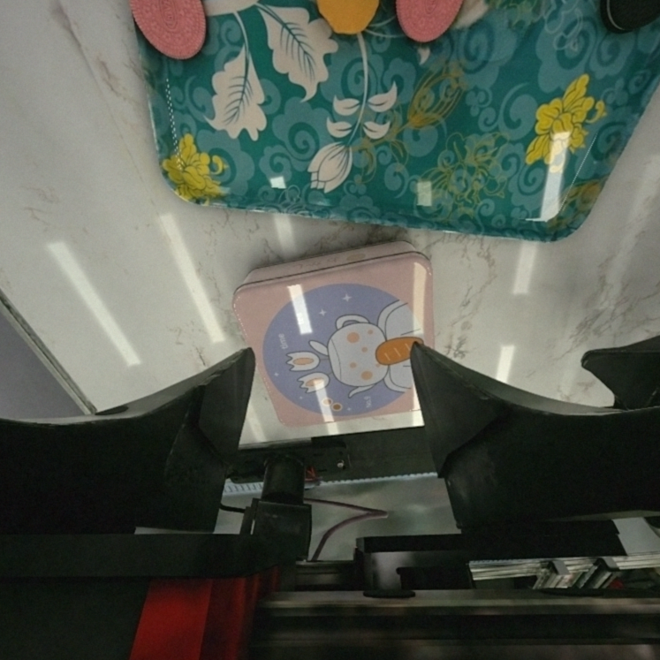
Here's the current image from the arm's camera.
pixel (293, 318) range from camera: 25.9 centimeters
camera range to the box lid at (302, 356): 28.1 centimeters
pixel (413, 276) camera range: 23.9 centimeters
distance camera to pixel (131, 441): 6.4 centimeters
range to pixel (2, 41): 21.1 centimeters
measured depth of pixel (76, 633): 2.3 centimeters
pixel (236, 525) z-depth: 56.4 centimeters
